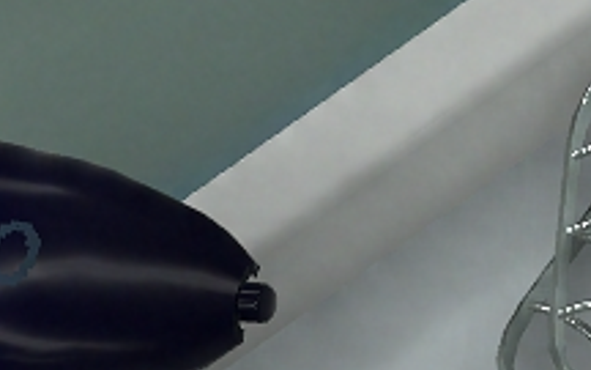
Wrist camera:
Tell me if the spot at (321, 275) is nearer to the camera than 9.7 centimeters.
Answer: No.
Is the spot at (149, 272) farther from the camera than the spot at (340, 319), or is it the other way around?
Answer: The spot at (340, 319).
distance from the spot at (239, 368) to the spot at (340, 319)? Use centimetres.
Answer: Roughly 1.9 centimeters.
